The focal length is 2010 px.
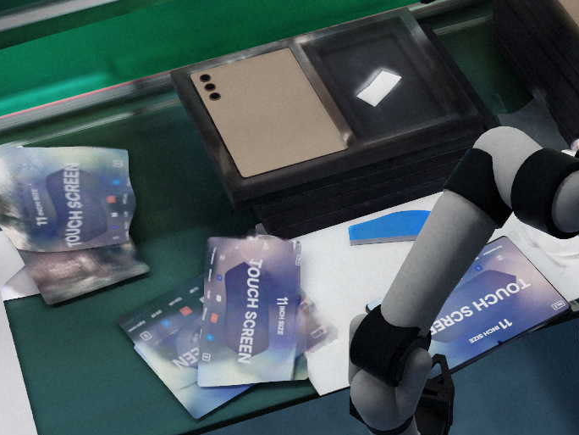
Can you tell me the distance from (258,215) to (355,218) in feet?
0.487

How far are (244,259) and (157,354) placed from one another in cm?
20.6

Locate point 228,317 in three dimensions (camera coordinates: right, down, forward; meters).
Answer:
(-0.088, 0.146, 2.939)

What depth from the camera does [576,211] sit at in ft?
7.620

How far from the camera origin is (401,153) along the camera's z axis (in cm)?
301.8

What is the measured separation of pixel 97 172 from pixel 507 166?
3.104 feet

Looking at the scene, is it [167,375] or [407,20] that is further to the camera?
[407,20]

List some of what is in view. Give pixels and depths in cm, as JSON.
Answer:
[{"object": "black tray", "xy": [387, 89], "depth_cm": 311.6}, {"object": "blue squeegee", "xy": [385, 227], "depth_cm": 305.3}, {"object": "purple printed packet", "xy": [248, 326], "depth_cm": 292.7}, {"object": "tan tablet", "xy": [276, 101], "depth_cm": 308.8}]

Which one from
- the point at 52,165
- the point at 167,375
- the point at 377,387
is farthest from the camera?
the point at 52,165

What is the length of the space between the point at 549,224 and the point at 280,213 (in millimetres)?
745

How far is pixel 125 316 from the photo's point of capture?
2.953m

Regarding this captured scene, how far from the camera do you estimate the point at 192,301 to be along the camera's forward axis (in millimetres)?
2967

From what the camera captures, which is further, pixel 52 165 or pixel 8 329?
pixel 52 165

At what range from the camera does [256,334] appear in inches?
114.83

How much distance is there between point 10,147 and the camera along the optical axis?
318.5 cm

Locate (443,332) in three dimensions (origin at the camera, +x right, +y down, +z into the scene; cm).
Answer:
(22.4, 16.7, 291.4)

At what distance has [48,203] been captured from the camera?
10.181 feet

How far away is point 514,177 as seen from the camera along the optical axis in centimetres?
237.4
